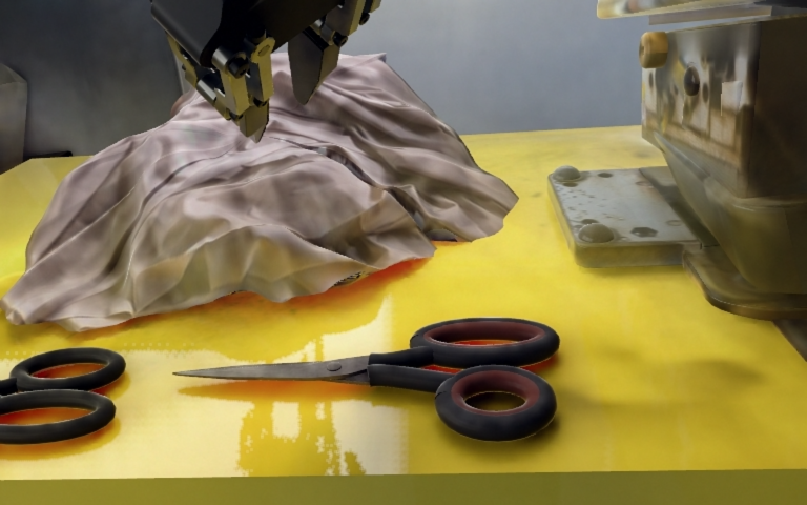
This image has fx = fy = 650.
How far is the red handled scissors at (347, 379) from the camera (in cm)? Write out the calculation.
Actual size ~ 14.9 cm
Edges: (224, 379), (543, 379)
Size in pixels = 543 - 224 = 319 px
Distance = focal length * actual size / size in pixels = 650 * 14.9 / 319 = 30.4 cm
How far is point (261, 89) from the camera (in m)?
0.24
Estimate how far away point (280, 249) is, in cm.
37.9
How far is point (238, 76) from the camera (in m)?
0.21
